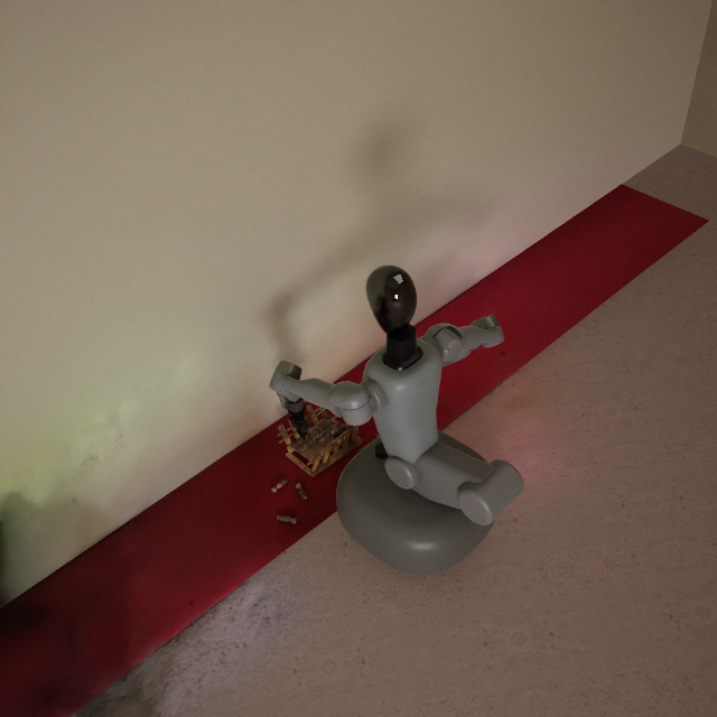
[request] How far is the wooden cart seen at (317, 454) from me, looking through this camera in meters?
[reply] 3.8
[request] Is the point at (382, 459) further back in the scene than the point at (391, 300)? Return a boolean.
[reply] true
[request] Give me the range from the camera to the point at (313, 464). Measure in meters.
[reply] 3.8
